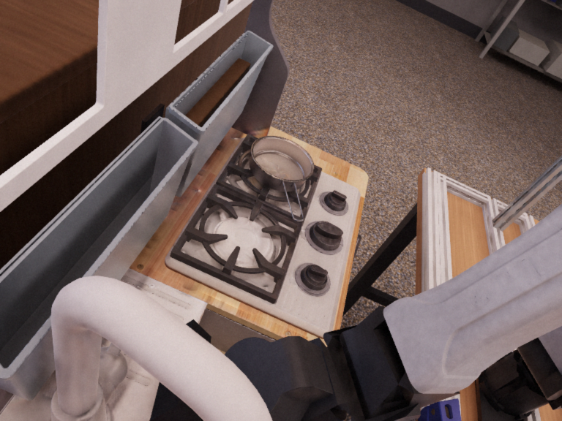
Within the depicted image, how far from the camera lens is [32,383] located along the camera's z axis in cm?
28.7

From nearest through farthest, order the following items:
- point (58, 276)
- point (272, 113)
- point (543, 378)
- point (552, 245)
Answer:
point (552, 245)
point (58, 276)
point (543, 378)
point (272, 113)

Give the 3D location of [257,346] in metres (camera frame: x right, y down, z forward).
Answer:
(-0.017, 0.097, 0.292)

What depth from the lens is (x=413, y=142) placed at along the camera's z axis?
201.5 centimetres

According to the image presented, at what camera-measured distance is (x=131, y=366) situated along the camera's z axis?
400 millimetres

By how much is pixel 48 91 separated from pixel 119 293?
0.34 metres

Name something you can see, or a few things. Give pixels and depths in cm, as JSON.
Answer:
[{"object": "stove knob", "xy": [326, 230], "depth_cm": 56.9}, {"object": "tap spout", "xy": [151, 335], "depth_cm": 17.8}]

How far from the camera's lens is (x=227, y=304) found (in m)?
0.48

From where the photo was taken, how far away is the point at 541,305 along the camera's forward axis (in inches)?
9.16

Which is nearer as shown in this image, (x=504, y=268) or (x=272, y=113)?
(x=504, y=268)

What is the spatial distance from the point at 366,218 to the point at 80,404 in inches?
51.60

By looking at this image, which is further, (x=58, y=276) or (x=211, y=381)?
(x=58, y=276)

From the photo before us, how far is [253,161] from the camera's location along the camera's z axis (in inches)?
23.01

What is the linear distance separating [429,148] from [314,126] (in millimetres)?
630

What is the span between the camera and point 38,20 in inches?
18.63

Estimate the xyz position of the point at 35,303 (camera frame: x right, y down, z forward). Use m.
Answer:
(-0.184, 0.070, 0.308)

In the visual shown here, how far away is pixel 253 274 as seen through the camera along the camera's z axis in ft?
1.66

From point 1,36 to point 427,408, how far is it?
594 mm
